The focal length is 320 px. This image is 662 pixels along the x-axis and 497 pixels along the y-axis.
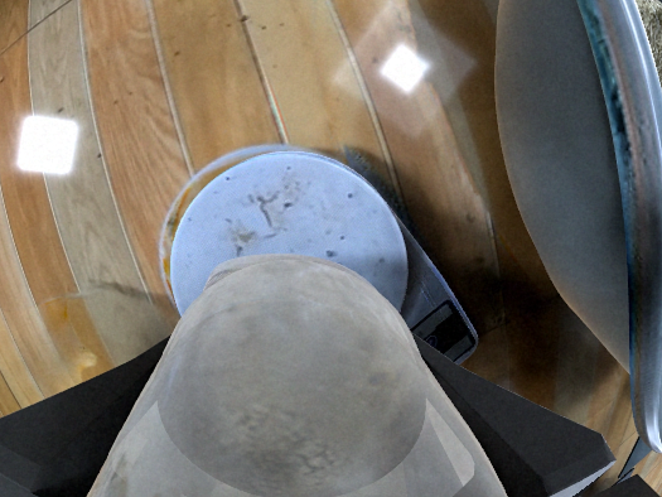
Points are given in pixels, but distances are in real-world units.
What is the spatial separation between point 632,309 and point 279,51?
23.1 cm

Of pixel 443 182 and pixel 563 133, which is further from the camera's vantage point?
pixel 443 182

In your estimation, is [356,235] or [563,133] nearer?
[563,133]

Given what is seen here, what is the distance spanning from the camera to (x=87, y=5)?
0.523ft

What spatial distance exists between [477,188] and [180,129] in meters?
0.214

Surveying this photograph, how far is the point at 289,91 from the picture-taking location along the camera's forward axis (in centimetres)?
19.5

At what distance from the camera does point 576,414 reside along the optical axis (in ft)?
0.938

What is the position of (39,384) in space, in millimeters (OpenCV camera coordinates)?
(-295, 148, 217)

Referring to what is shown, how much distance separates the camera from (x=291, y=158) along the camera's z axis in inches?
6.45

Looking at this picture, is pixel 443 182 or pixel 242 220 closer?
pixel 242 220

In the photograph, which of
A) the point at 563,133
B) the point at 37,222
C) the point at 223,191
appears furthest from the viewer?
the point at 37,222

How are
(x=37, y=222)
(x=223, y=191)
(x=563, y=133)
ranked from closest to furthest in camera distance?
(x=563, y=133) → (x=223, y=191) → (x=37, y=222)

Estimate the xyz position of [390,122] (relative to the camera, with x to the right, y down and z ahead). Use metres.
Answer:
(0.041, -0.084, 0.205)

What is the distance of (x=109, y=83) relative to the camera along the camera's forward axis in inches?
7.01

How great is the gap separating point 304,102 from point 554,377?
348mm

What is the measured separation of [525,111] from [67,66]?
321mm

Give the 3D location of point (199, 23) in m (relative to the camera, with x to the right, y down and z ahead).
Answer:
(-0.091, -0.160, 0.178)

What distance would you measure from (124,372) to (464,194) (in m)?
0.225

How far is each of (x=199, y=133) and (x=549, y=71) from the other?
0.665 feet

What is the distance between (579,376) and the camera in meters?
0.272

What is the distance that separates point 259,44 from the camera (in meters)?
0.186

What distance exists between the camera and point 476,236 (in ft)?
0.741

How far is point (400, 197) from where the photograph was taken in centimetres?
21.5
